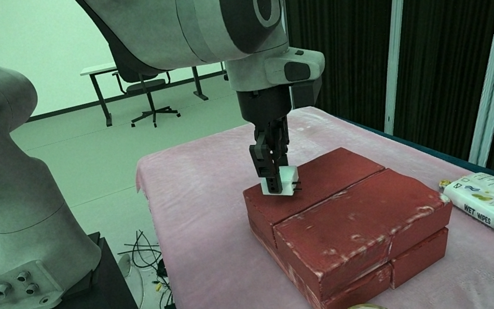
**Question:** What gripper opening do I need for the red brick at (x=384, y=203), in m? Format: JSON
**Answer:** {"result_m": 0.12}

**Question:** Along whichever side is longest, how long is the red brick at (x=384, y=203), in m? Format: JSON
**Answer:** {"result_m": 0.24}

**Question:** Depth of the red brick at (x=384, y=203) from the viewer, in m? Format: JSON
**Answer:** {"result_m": 0.44}

